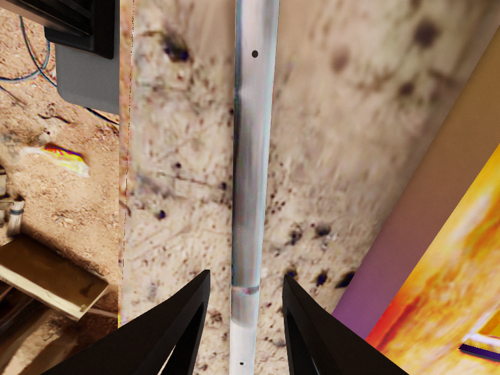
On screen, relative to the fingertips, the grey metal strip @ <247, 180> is higher.
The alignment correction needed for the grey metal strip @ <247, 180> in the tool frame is 0.0 inches right and 2.1 inches up.
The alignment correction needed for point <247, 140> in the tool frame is 0.0 inches right and 2.8 inches up.
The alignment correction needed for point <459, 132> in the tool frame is 3.7 inches right and 3.0 inches up.
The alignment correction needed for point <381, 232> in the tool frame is 3.0 inches right and 0.8 inches up.
